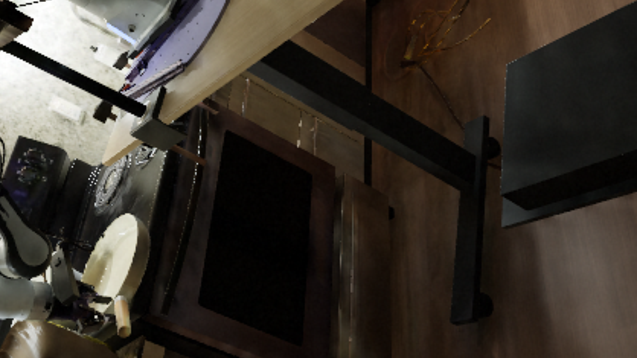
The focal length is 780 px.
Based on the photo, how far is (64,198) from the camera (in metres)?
2.52

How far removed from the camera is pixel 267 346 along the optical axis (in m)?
2.06

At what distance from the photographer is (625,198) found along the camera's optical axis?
202.0 cm

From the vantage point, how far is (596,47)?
167.8 cm

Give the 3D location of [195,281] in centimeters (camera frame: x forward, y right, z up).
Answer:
(200.3, -31.6, -26.0)

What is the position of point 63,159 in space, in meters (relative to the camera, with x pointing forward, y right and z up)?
(2.571, -0.857, 0.066)

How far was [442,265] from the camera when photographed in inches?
96.58

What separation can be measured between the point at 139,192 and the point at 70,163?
1.817 feet

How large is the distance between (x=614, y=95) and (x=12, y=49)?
116.7cm

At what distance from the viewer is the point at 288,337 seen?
2121 mm

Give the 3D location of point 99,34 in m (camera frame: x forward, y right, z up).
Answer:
(3.079, -0.886, 0.585)

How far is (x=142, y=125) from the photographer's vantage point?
1510mm

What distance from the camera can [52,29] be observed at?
2.93 m

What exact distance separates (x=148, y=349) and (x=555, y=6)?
164.8 cm

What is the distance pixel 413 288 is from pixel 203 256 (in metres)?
0.77

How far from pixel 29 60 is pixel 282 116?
133.4 cm

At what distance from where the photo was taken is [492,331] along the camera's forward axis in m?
2.19

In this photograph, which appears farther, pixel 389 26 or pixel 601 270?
pixel 389 26

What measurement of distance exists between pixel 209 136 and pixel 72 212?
1.950 feet
